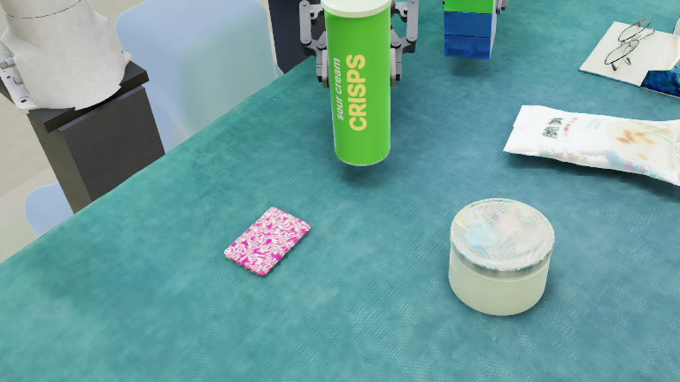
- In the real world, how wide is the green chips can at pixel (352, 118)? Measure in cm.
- 6.5 centimeters
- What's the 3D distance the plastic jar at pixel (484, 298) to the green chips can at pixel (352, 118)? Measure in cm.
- 23.9 centimeters
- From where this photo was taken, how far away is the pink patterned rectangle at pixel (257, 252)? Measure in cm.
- 74.3 centimeters
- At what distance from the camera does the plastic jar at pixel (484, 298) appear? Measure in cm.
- 65.8 centimeters
